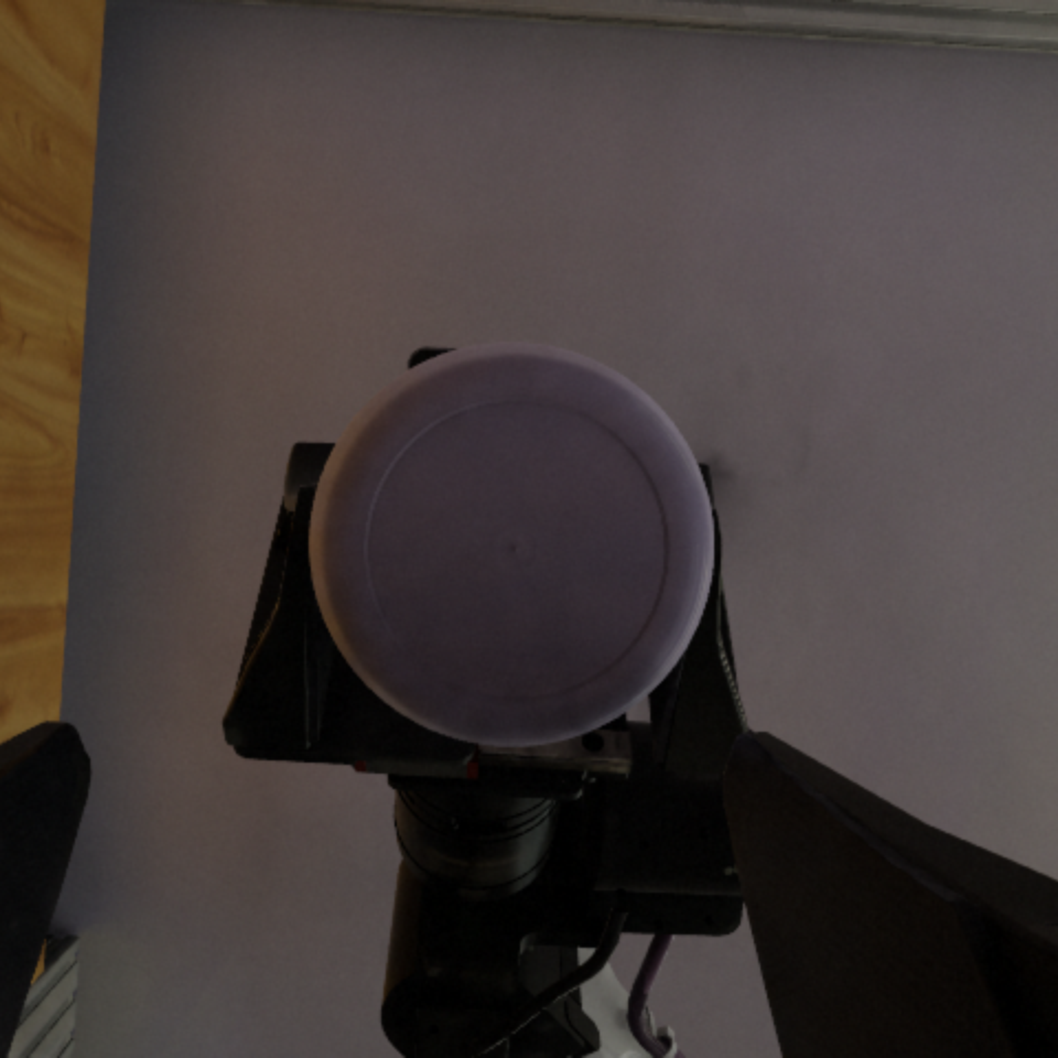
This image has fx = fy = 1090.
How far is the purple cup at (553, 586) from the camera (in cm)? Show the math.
Actual span ≈ 5.6 cm
Edge pixels: (368, 401), (654, 687)
Apparent span = √((654 - 368)² + (687 - 401)²) = 404 px
Distance from the camera = focal length × actual span / apparent span = 1090 × 5.6 / 404 = 15.1 cm
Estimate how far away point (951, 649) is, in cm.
83.1
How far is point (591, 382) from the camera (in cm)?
14.9
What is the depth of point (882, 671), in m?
0.832
